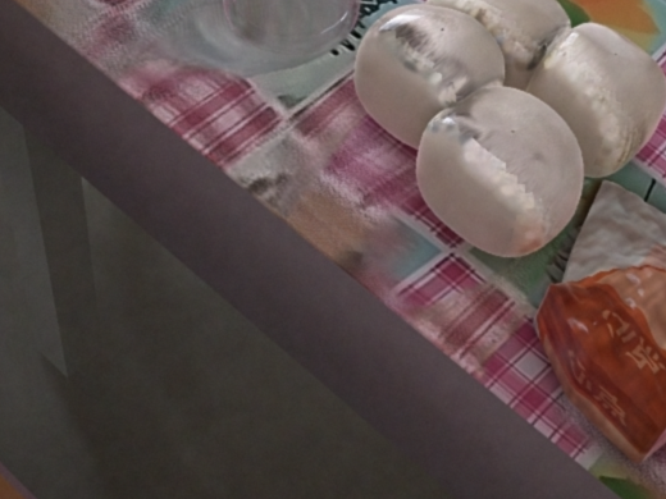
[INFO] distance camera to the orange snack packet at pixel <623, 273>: 668 mm
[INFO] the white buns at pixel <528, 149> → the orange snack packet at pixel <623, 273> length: 83 mm
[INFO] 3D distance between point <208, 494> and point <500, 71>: 817 mm
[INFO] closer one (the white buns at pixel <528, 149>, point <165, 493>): The white buns at pixel <528, 149>
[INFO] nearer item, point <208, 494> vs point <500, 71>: Point <500, 71>
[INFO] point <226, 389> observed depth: 1459 mm
